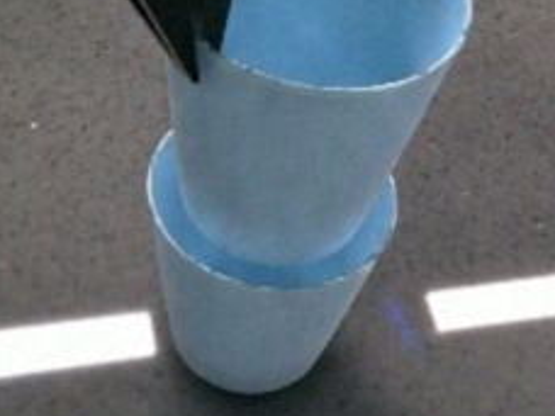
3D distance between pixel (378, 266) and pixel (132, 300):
102 mm
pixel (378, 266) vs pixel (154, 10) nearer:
pixel (154, 10)
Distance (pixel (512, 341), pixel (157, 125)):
180 mm
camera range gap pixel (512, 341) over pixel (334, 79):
74 mm
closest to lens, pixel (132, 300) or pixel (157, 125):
pixel (132, 300)
